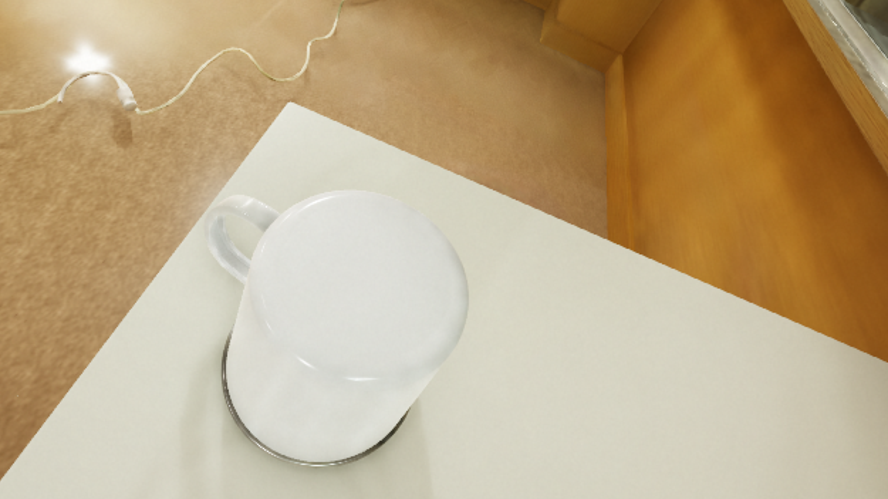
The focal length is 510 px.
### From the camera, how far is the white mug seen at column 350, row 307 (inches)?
approximately 7.2 inches

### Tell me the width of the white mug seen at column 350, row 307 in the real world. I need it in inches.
approximately 4.0 inches

